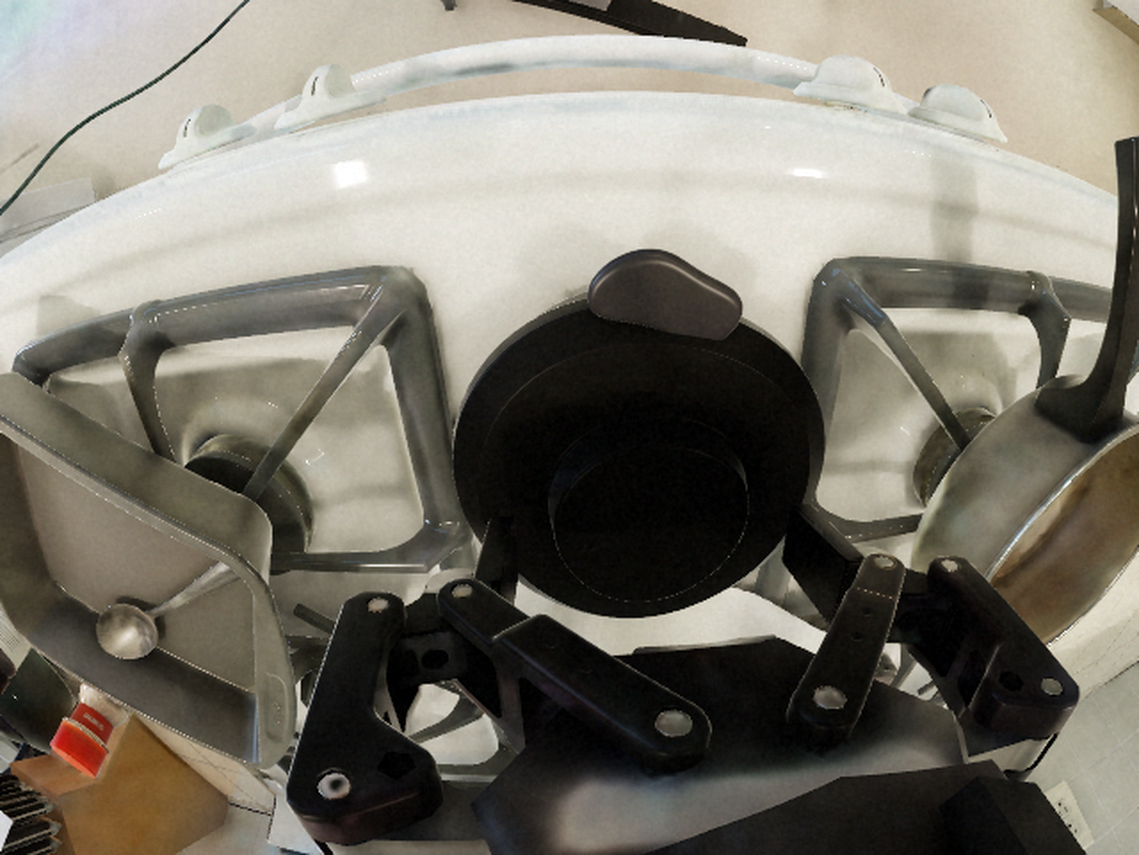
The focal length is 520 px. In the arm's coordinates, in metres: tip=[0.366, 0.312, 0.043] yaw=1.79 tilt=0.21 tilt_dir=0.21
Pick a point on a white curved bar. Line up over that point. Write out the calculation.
White curved bar: at (698, 57)
Where the gripper would land: (634, 453)
Offset right in the picture ≈ 0.058 m
Offset up in the picture ≈ 0.181 m
Picture right, in the arm's axes = (cos(yaw), sin(yaw)) = (cos(1.79), sin(1.79)) = (-0.217, 0.976)
Picture up, in the arm's axes = (-sin(yaw), cos(yaw)) = (-0.976, -0.217)
Move = offset right × picture right + offset up × picture up = 0.058 × (-0.217, 0.976) + 0.181 × (-0.976, -0.217) = (-0.189, 0.017) m
Target = tip + move = (0.366, 0.312) + (-0.189, 0.017) = (0.177, 0.329) m
Distance to move = √((-0.189)² + 0.017²) = 0.190 m
Already lined up (within 0.02 m)? 0.190 ≥ 0.02, so no
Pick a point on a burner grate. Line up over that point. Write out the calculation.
Burner grate: at (225, 314)
Where the gripper would land: (634, 453)
Offset right in the picture ≈ -0.159 m
Offset up in the picture ≈ 0.066 m
Picture right, in the arm's axes = (cos(yaw), sin(yaw)) = (cos(1.79), sin(1.79)) = (-0.217, 0.976)
Picture up, in the arm's axes = (-sin(yaw), cos(yaw)) = (-0.976, -0.217)
Move = offset right × picture right + offset up × picture up = -0.159 × (-0.217, 0.976) + 0.066 × (-0.976, -0.217) = (-0.030, -0.170) m
Target = tip + move = (0.366, 0.312) + (-0.030, -0.170) = (0.336, 0.142) m
Distance to move = √((-0.030)² + (-0.170)²) = 0.173 m
Already lined up (within 0.02 m)? 0.173 ≥ 0.02, so no
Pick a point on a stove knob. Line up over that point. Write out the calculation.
Stove knob: at (848, 81)
Where the gripper would land: (634, 453)
Offset right in the picture ≈ 0.112 m
Offset up in the picture ≈ 0.163 m
Picture right, in the arm's axes = (cos(yaw), sin(yaw)) = (cos(1.79), sin(1.79)) = (-0.217, 0.976)
Picture up, in the arm's axes = (-sin(yaw), cos(yaw)) = (-0.976, -0.217)
Move = offset right × picture right + offset up × picture up = 0.112 × (-0.217, 0.976) + 0.163 × (-0.976, -0.217) = (-0.183, 0.074) m
Target = tip + move = (0.366, 0.312) + (-0.183, 0.074) = (0.183, 0.386) m
Distance to move = √((-0.183)² + 0.074²) = 0.197 m
Already lined up (within 0.02 m)? 0.197 ≥ 0.02, so no
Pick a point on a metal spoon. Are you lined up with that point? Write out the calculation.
Metal spoon: at (134, 635)
Where the gripper would land: (634, 453)
Offset right in the picture ≈ -0.308 m
Offset up in the picture ≈ -0.118 m
Picture right, in the arm's axes = (cos(yaw), sin(yaw)) = (cos(1.79), sin(1.79)) = (-0.217, 0.976)
Picture up, in the arm's axes = (-sin(yaw), cos(yaw)) = (-0.976, -0.217)
Move = offset right × picture right + offset up × picture up = -0.308 × (-0.217, 0.976) + (-0.118) × (-0.976, -0.217) = (0.182, -0.275) m
Target = tip + move = (0.366, 0.312) + (0.182, -0.275) = (0.548, 0.037) m
Distance to move = √(0.182² + (-0.275)²) = 0.330 m
Lined up (within 0.02 m)? 0.330 ≥ 0.02, so no
